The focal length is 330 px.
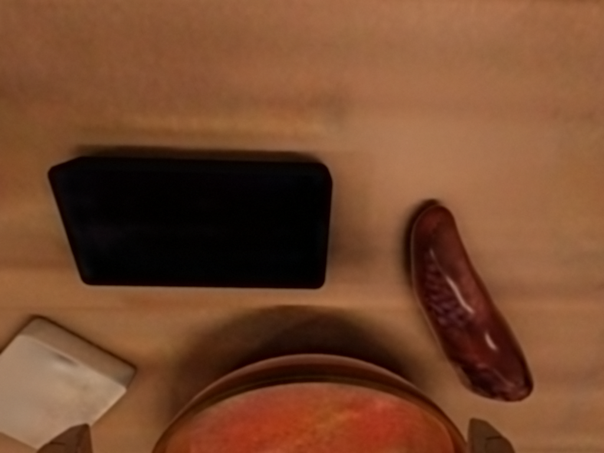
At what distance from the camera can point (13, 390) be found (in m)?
0.218

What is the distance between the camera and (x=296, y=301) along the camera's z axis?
0.215 m

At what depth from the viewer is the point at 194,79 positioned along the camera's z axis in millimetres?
162

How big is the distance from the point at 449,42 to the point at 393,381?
0.578 feet

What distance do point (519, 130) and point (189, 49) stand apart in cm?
17.0

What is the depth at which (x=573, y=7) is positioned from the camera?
153mm

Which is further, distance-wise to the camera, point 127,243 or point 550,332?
point 550,332

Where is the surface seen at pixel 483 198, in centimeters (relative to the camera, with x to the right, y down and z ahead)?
(10.3, -1.6, 18.9)

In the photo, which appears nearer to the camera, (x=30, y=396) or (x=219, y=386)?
(x=219, y=386)

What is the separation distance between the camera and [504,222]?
0.640ft

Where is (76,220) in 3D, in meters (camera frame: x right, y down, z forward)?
(-0.109, -0.003, 0.162)

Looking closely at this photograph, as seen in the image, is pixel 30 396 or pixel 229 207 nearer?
pixel 229 207

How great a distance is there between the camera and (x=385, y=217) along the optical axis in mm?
193

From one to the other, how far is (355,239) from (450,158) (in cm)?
6.8

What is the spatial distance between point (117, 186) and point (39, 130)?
0.059m

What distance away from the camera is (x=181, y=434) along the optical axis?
0.734ft

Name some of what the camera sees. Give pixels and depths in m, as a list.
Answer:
- black rectangular block (219, 210): 0.161 m
- dark red pepper (440, 253): 0.175 m

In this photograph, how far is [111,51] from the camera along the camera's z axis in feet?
0.514
